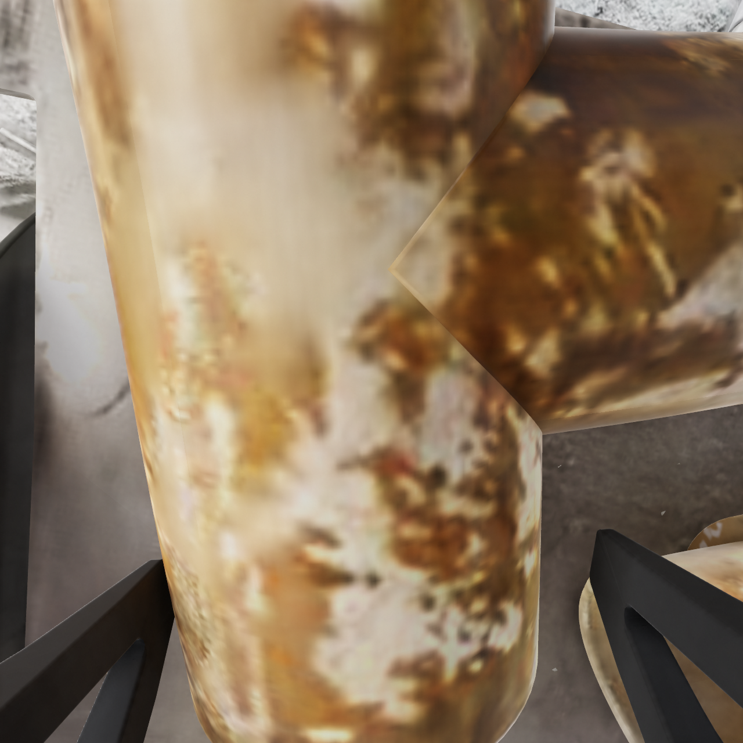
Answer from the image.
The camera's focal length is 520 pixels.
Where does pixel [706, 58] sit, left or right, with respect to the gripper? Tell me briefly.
Easy: right.

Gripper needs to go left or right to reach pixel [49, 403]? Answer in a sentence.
For pixel [49, 403], it's left.

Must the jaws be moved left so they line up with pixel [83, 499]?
Yes.

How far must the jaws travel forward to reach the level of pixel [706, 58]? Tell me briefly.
About 1.4cm.

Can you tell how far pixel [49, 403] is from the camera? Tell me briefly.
Somewhere near 15.7cm.

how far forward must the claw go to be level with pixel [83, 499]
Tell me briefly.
About 5.0cm.

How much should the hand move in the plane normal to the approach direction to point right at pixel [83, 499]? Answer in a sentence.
Move 9.2cm to the left and 2.1cm down.

